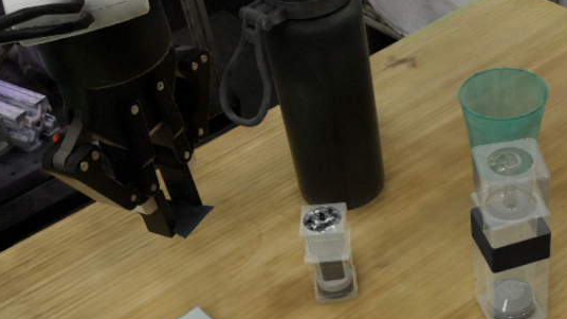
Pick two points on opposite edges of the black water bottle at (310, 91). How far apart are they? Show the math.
Actual size ≈ 12.7 cm
Edges: (221, 104), (373, 83)
Size in pixels = sqrt((373 - 221)^2 + (104 - 83)^2) = 153 px
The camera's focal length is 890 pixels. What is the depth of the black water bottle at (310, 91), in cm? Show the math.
Depth = focal length * actual size / size in pixels = 890 * 12.7 / 153 = 73.9 cm
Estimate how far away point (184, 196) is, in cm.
61.0
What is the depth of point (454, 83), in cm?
94.1
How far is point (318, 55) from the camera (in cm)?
69.6
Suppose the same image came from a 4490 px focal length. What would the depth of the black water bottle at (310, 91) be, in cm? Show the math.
Depth = focal length * actual size / size in pixels = 4490 * 12.7 / 153 = 372.7 cm
